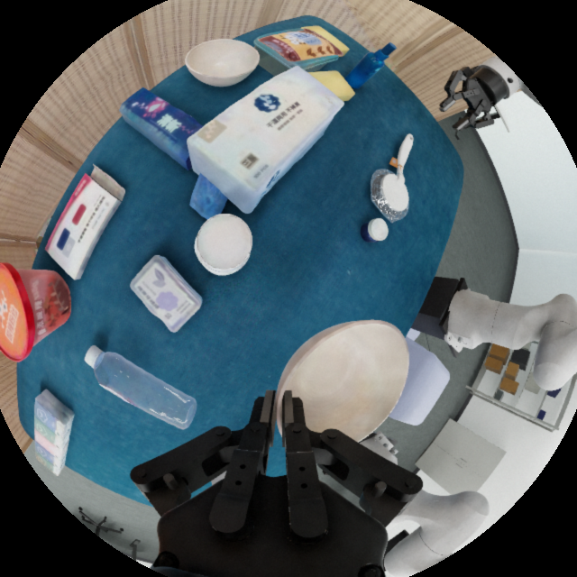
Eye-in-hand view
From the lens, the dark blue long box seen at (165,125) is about 19.1cm away.
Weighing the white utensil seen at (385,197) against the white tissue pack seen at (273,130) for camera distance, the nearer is the white tissue pack.
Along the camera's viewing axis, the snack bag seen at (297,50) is 18.9cm out.
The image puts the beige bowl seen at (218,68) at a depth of 22.0cm.
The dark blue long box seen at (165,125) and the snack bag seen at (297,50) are 24.0cm apart.
